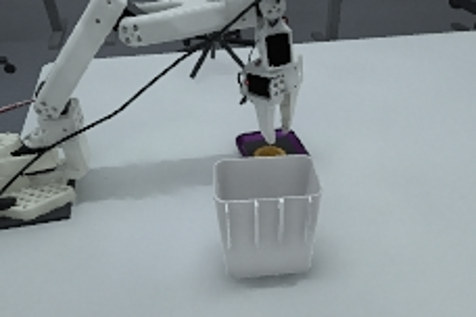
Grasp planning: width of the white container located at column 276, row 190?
8.8 centimeters

